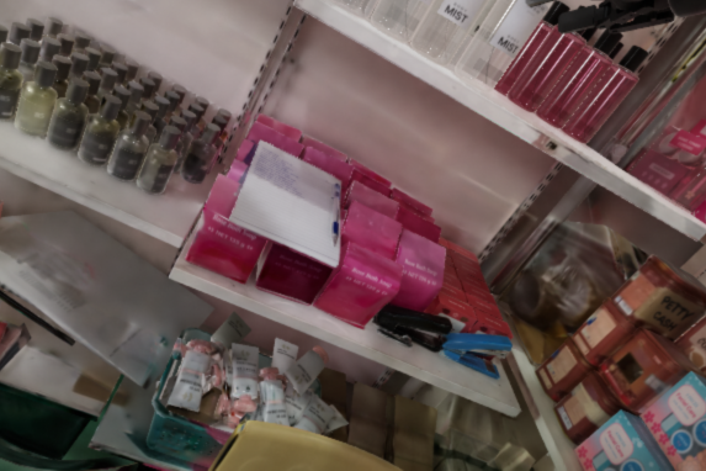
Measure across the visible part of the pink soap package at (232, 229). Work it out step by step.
True span ≈ 9.0 cm
Edge pixels: (200, 216), (266, 243)
Span in pixels = √((266 - 200)² + (243 - 216)²) = 71 px
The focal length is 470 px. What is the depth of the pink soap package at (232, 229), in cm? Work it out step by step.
Depth = focal length · true span / span in pixels = 470 · 9.0 / 71 = 59.6 cm
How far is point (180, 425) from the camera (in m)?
0.771
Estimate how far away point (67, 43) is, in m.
0.756
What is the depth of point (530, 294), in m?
1.006
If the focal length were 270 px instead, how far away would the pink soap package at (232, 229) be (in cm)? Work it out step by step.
Depth = focal length · true span / span in pixels = 270 · 9.0 / 71 = 34.2 cm
